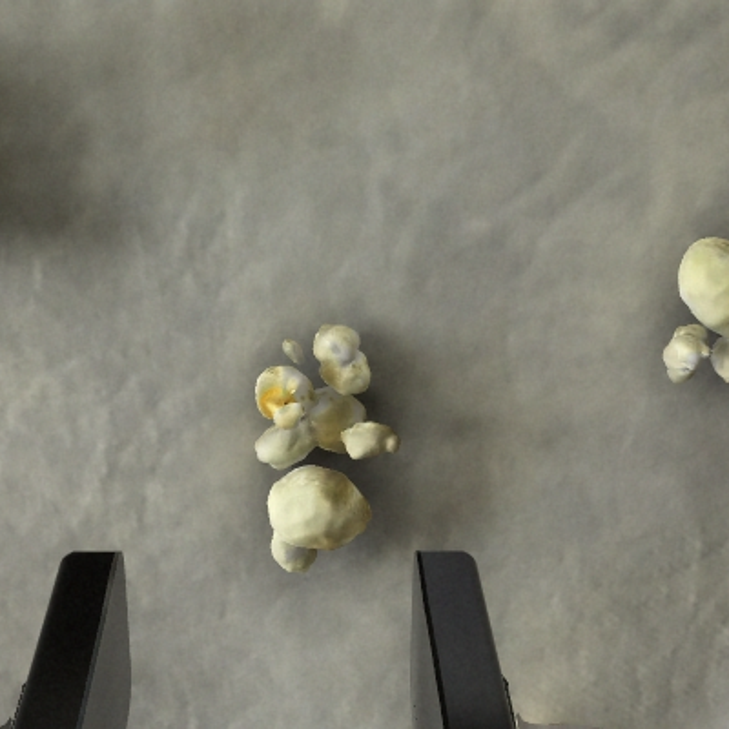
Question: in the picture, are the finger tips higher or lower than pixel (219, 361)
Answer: lower

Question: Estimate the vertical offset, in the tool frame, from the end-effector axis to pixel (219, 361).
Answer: 0.6 cm up

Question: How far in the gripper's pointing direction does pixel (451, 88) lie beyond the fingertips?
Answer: 5.7 cm

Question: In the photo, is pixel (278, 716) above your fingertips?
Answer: no

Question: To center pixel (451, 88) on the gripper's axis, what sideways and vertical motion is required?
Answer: 2.5 cm right and 4.9 cm up

